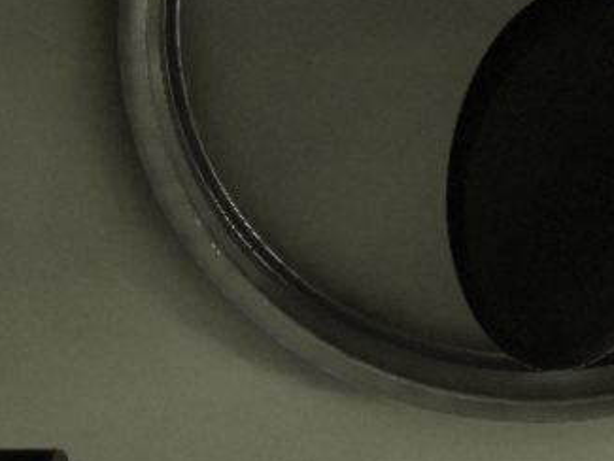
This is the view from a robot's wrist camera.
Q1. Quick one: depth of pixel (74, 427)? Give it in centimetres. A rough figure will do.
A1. 29 cm from the camera.

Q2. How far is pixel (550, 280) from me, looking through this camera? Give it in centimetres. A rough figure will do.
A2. Its depth is about 20 cm.

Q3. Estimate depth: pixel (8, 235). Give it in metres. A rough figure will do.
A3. About 0.27 m from the camera.

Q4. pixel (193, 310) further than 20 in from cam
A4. no

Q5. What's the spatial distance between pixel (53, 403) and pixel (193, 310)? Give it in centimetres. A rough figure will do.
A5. Estimated: 4 cm.

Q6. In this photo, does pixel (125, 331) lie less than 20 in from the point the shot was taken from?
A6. yes

